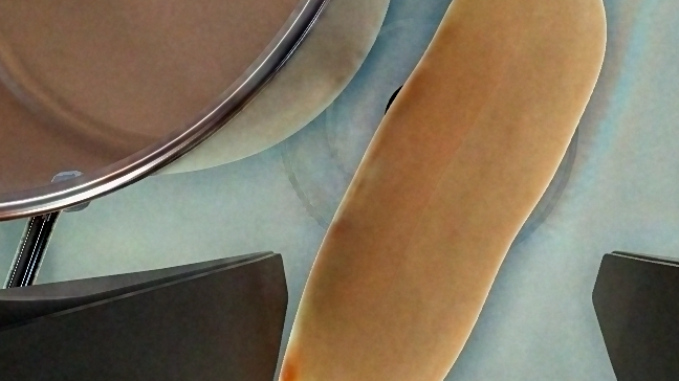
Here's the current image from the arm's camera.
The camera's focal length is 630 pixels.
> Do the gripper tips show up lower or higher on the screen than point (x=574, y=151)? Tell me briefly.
In the shot, the gripper tips appear lower than point (x=574, y=151).
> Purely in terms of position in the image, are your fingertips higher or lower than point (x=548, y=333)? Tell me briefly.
The fingertips are higher in the image.
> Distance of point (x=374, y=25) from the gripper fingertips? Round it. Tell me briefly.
The gap is 5 centimetres.
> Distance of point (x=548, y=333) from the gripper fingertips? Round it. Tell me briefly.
The gap is 4 centimetres.
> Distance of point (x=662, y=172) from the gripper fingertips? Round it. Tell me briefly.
The gap is 5 centimetres.
